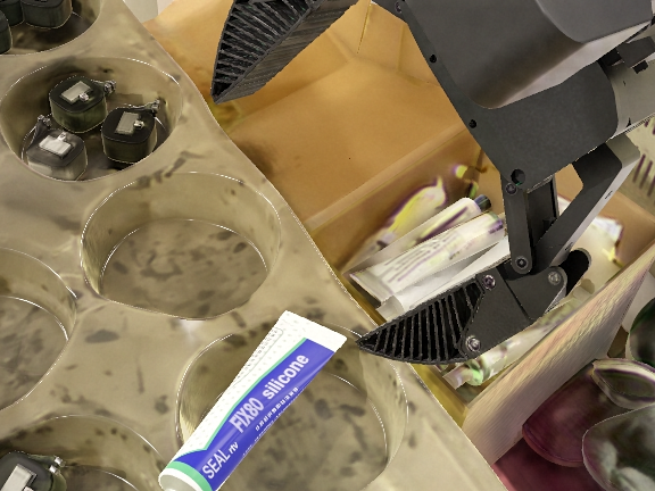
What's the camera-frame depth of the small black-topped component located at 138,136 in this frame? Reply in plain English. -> About 61.7 cm from the camera.
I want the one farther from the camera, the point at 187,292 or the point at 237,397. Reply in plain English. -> The point at 187,292 is further away.
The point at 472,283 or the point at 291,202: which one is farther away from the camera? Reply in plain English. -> The point at 291,202 lies farther out.
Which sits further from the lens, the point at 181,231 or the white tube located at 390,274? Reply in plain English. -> The white tube located at 390,274 lies farther out.
